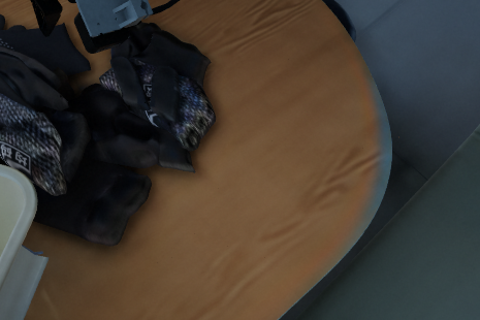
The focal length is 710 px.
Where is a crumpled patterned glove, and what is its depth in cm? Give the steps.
Pixel: (185, 104)
Edge pixels: (132, 56), (215, 114)
Span in the image = sqrt((215 - 132)^2 + (114 - 56)^2) = 101 px
Real span ≈ 11.9 cm
Depth = focal length * real span / span in the image = 710 * 11.9 / 101 = 83.7 cm
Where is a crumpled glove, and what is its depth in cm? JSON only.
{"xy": [31, 140], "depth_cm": 69.6}
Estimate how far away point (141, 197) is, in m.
0.742
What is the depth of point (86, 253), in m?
0.718
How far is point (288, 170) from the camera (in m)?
0.816
